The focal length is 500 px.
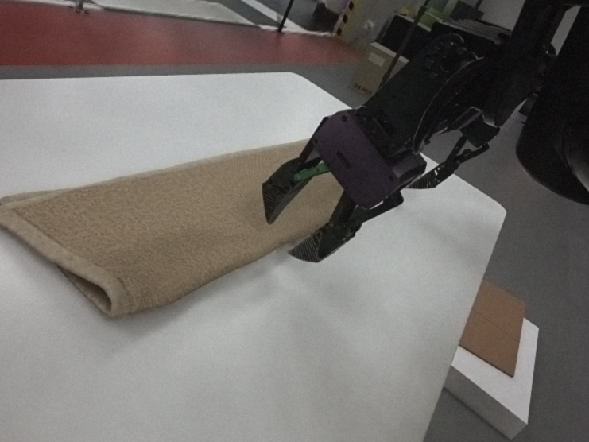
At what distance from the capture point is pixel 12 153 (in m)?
0.494

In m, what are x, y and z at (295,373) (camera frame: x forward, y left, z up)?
(0.422, -0.001, -0.129)

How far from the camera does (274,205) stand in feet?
1.632

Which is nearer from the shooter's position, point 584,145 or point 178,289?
point 584,145

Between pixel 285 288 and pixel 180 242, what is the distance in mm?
117

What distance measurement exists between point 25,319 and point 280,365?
0.199 metres

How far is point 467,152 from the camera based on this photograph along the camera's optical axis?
79.9 centimetres

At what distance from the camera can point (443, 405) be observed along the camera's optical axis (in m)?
1.708

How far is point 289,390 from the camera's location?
404 mm

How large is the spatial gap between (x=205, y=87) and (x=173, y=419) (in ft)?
2.175

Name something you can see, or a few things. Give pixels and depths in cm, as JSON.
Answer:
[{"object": "white box", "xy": [492, 387], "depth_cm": 174.2}]

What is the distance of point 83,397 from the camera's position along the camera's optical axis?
323 millimetres

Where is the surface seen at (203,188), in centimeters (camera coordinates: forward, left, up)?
(58.3, 10.7, 3.8)

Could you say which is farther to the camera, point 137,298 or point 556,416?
point 556,416

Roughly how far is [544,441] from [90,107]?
6.148ft

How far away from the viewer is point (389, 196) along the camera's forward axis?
1.356 feet

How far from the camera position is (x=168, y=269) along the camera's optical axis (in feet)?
1.430

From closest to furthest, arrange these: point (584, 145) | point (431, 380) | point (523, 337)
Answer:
point (584, 145)
point (431, 380)
point (523, 337)
